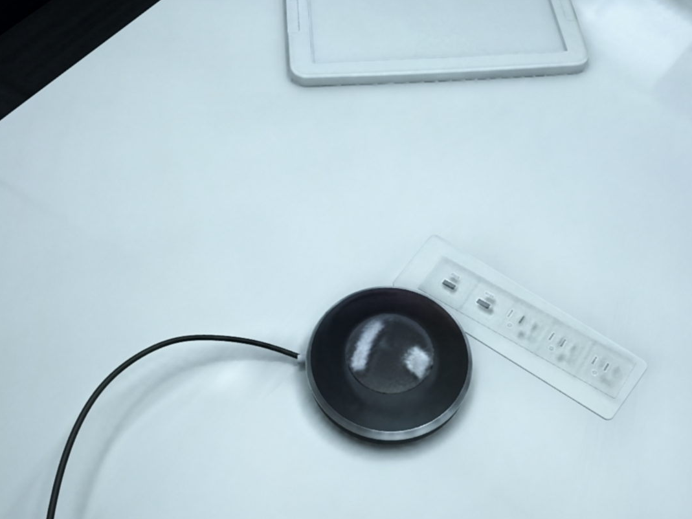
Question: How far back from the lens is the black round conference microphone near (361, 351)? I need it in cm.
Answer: 62.8 cm, roughly.

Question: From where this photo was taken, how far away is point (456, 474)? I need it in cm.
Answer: Maybe 61.0 cm.

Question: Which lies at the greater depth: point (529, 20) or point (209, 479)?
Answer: Point (529, 20) is further away.

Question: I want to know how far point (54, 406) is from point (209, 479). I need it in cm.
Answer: About 14.7 cm, straight-line.

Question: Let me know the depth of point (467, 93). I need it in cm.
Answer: Estimated at 83.3 cm.

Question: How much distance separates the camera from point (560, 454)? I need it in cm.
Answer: I'd say 61.7 cm.

